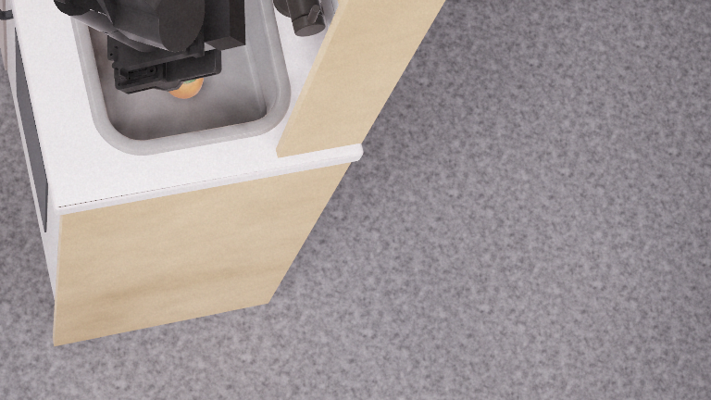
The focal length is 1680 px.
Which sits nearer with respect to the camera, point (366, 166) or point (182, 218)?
point (182, 218)

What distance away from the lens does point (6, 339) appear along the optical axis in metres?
2.059

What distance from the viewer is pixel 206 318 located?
2112mm

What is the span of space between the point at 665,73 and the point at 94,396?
35.49 inches

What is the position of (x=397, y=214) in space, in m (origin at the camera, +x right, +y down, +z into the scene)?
(0.055, 0.019, 2.199)

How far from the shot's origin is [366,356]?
2136mm

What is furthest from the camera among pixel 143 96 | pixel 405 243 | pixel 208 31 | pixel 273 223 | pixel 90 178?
pixel 405 243

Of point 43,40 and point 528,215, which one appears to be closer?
point 43,40

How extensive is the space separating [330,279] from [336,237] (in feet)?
0.185

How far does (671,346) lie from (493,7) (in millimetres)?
521

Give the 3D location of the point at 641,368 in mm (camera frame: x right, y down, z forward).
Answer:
(375, 222, 2199)

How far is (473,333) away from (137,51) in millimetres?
853

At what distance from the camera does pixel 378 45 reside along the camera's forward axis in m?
1.282

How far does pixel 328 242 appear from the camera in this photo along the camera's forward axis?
2170 mm

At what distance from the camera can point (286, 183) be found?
1.599 metres

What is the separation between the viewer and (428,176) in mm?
2222

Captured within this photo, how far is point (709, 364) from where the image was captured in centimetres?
221.9
